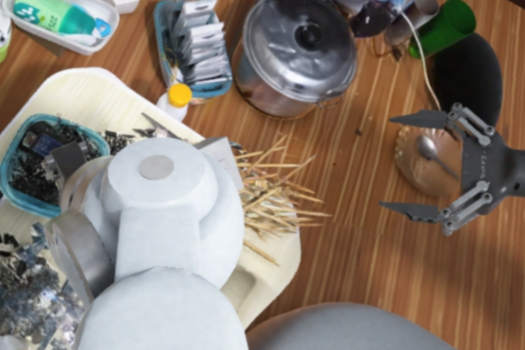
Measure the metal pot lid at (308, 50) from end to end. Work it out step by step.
Real size: about 23.6 cm
Endpoints: (258, 0), (345, 87)
Size in pixels = sqrt((345 - 258)^2 + (87 - 0)^2) = 123 px
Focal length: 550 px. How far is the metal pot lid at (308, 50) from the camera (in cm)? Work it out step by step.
Depth = focal length * real size / size in pixels = 550 * 23.6 / 123 = 105.5 cm
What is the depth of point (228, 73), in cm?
105.4
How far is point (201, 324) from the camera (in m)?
0.219
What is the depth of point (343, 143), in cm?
117.9
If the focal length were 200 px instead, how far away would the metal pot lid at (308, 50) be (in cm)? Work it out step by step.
Depth = focal length * real size / size in pixels = 200 * 23.6 / 123 = 38.4 cm
